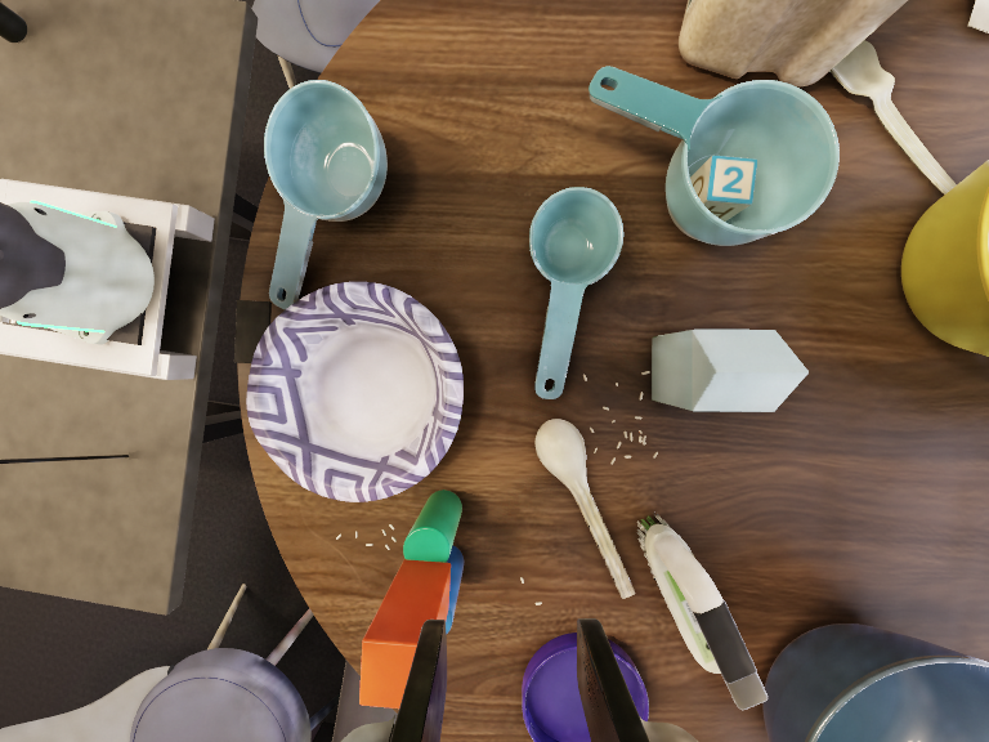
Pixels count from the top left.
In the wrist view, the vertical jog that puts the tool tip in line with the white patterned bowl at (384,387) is 68 mm up.
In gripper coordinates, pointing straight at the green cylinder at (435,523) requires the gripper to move down.
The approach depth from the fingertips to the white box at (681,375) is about 112 mm.
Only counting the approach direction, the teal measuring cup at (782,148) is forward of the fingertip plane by 124 mm.
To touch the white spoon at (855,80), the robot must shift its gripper 266 mm right, 299 mm up and 152 mm forward.
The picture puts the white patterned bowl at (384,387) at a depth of 259 mm.
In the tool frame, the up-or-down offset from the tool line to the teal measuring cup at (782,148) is 231 mm up.
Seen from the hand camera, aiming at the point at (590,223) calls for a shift up.
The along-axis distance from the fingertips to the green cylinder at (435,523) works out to 104 mm.
